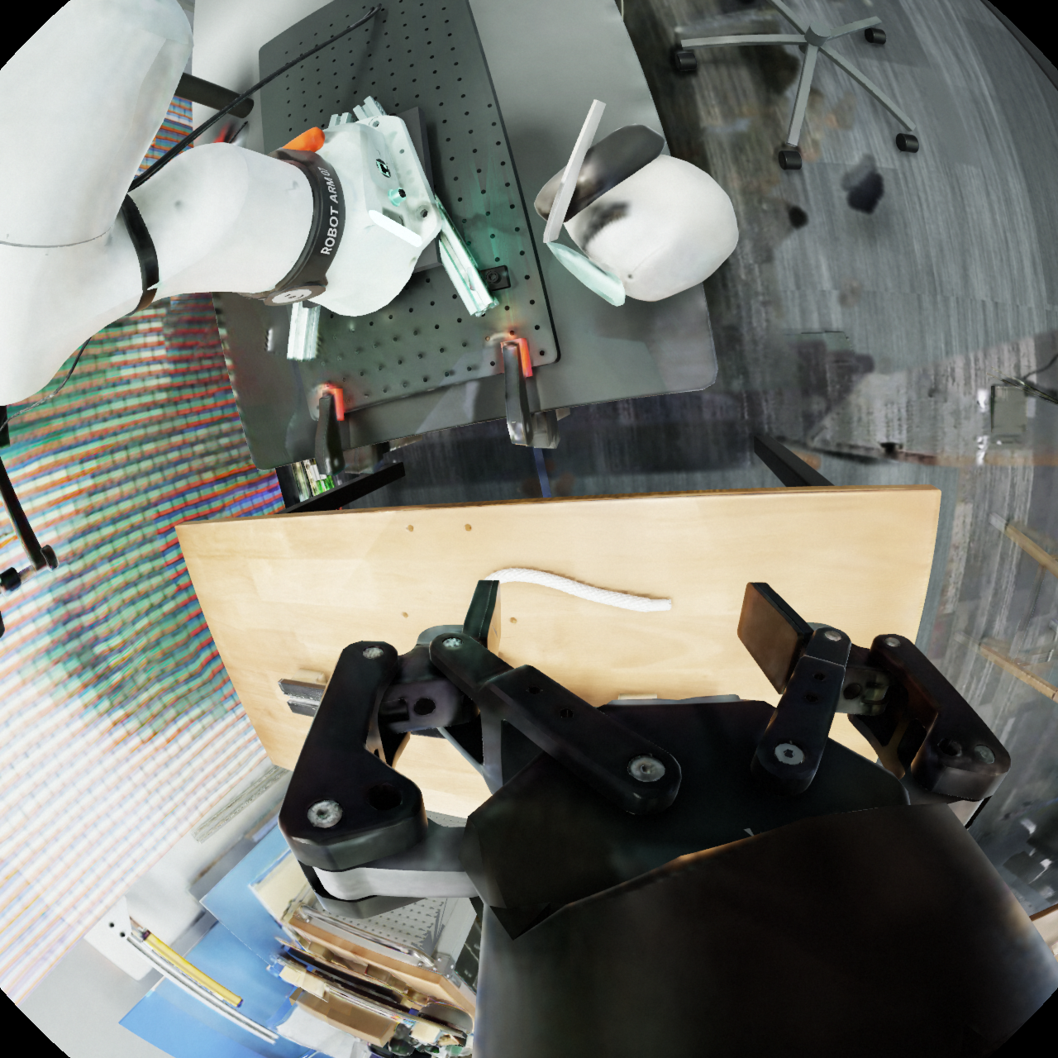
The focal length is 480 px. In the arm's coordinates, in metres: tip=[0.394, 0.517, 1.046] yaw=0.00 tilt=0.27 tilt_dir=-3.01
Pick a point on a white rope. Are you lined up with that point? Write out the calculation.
White rope: at (572, 585)
Where the gripper would land: (660, 395)
Offset right in the image: about -0.075 m
Offset up in the image: about -0.170 m
Image right, in the arm's axes = (cos(yaw), sin(yaw)) = (cos(0.00), sin(0.00)) = (1.000, 0.000)
Image up, in the arm's axes = (-sin(yaw), cos(yaw)) = (0.000, 1.000)
Move = offset right * image right + offset up * image up = -0.075 * (1.000, 0.000) + (-0.170) * (0.000, 1.000) = (-0.075, -0.170) m
Goal = tip + move = (0.394, 0.517) + (-0.075, -0.170) = (0.319, 0.347) m
Distance to move = sqrt((-0.075)^2 + (-0.170)^2) = 0.186 m
Lined up (within 0.02 m)? 0.186 >= 0.02, so no
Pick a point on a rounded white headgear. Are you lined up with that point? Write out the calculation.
Rounded white headgear: at (651, 210)
Where the gripper would land: (660, 395)
Offset right in the image: about -0.003 m
Offset up in the image: about 0.181 m
Image right, in the arm's axes = (cos(yaw), sin(yaw)) = (cos(0.00), sin(0.00)) = (1.000, 0.000)
Image up, in the arm's axes = (-sin(yaw), cos(yaw)) = (0.000, 1.000)
Move = offset right * image right + offset up * image up = -0.003 * (1.000, 0.000) + 0.181 * (0.000, 1.000) = (-0.003, 0.181) m
Goal = tip + move = (0.394, 0.517) + (-0.003, 0.181) = (0.391, 0.698) m
Distance to move = sqrt((-0.003)^2 + 0.181^2) = 0.181 m
Lined up (within 0.02 m)? 0.181 >= 0.02, so no
